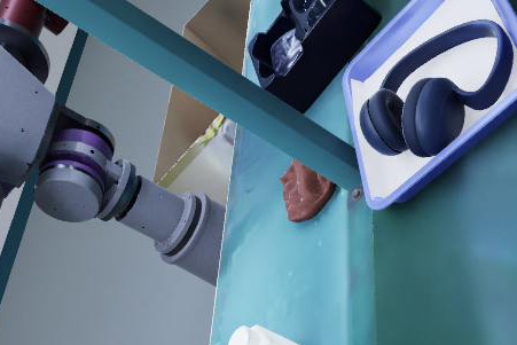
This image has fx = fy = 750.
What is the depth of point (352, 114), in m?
1.06
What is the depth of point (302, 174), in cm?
110.3
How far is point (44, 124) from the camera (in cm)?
131.1
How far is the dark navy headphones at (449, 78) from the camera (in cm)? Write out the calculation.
Real span ≈ 20.0 cm
Edge pixels: (374, 148), (503, 29)
Span in pixels = √((503 - 374)² + (148 - 29)²) = 176 px
Depth = focal length × real span / span in pixels = 750 × 20.0 / 176 = 85.2 cm
